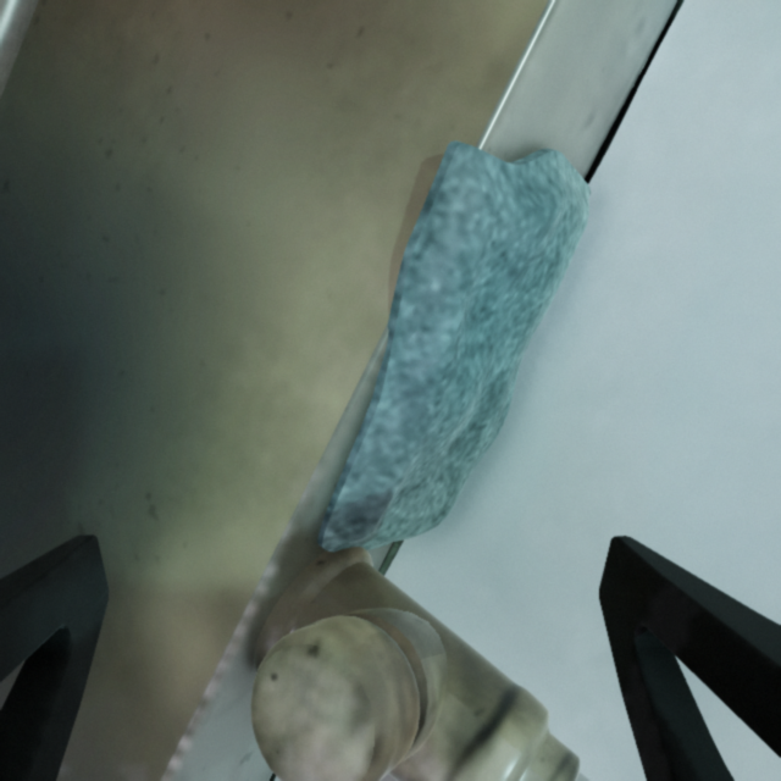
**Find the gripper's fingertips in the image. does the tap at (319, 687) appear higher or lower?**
lower

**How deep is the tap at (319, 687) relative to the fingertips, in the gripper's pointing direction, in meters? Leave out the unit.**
0.014

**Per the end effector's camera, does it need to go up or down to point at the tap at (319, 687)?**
down

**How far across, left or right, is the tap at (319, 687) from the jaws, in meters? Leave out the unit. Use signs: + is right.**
-0.010

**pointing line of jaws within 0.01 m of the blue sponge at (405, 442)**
no

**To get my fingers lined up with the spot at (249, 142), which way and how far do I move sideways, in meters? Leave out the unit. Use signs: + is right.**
-0.032

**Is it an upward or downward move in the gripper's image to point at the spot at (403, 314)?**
up

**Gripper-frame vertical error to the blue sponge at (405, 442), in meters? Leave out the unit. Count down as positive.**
0.019

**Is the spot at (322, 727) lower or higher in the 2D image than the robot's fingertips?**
lower

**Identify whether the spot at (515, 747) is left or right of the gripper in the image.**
right

